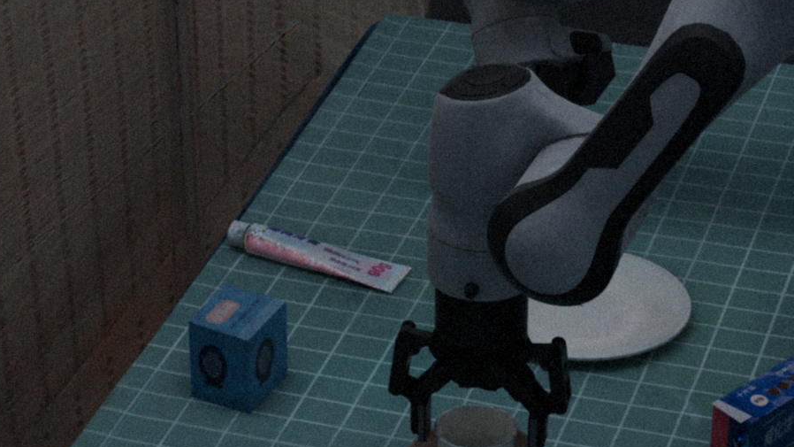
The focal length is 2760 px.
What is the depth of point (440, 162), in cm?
212.6
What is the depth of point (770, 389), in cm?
240.0
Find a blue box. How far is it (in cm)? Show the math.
Pixel: (243, 339)
Endpoints: (237, 287), (237, 410)
Apparent size = 410 − 287 = 123 px
Real size ≈ 11.3 cm
Distance from the camera = focal length × real size ÷ apparent size = 2760 × 11.3 ÷ 123 = 253.6 cm
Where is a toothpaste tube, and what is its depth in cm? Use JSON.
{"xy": [310, 253], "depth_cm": 268.4}
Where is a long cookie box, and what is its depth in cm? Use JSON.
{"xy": [743, 415], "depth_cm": 235.4}
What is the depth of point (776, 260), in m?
2.70
